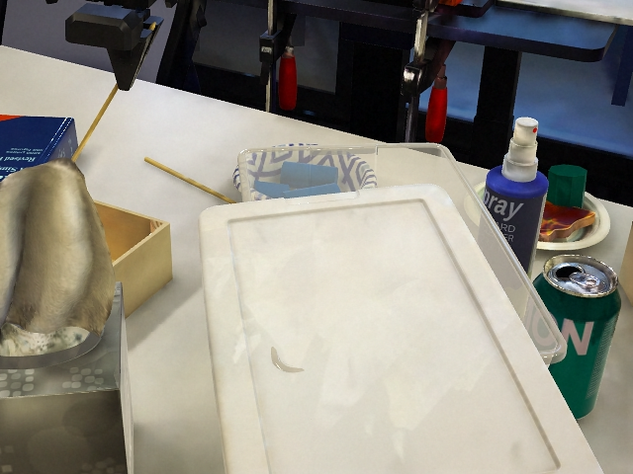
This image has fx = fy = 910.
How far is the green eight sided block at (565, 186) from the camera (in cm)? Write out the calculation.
Physical size ≈ 4.7 cm
Endpoints: (564, 206), (568, 164)
Size in the image = √((568 − 564)² + (206 − 164)²) = 42 px
Depth = focal length × physical size ÷ size in the image = 910 × 4.7 ÷ 42 = 101.8 cm
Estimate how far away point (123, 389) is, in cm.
55.8
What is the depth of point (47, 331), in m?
0.570
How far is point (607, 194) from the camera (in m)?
2.631
